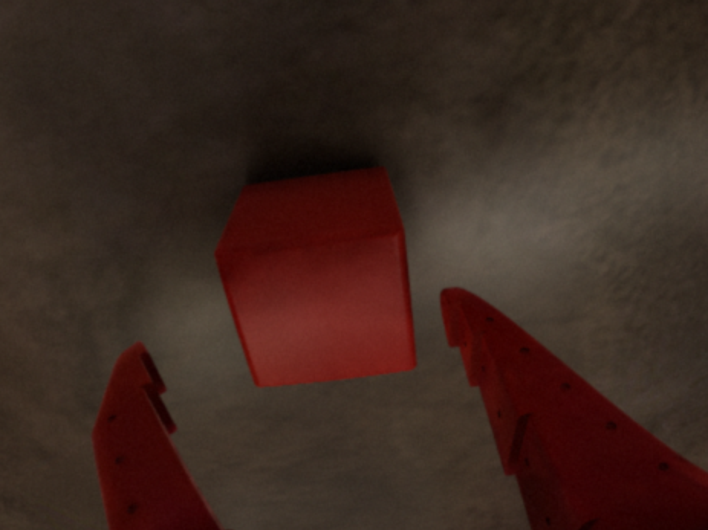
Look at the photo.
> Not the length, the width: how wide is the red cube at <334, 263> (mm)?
37 mm wide.
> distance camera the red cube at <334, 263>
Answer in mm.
Depth: 95 mm.
